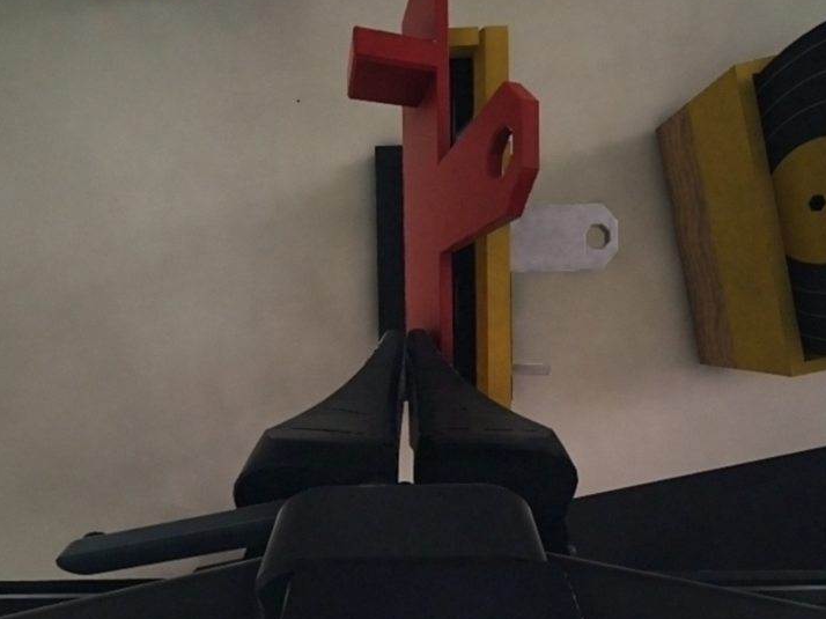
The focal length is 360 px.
gripper has to go right for point column 174, row 395? Reply YES or NO.
NO
In the gripper's own frame, what is the left/right and up/down move toward the slotted container near column 721, row 233?
0.189 m to the right; 0.013 m up
How far back from the lens is the slotted container near column 721, row 233?
roughly 0.215 m
What's the horizontal offset of point column 624, row 531 from the tool tip in this view?
0.161 m to the right
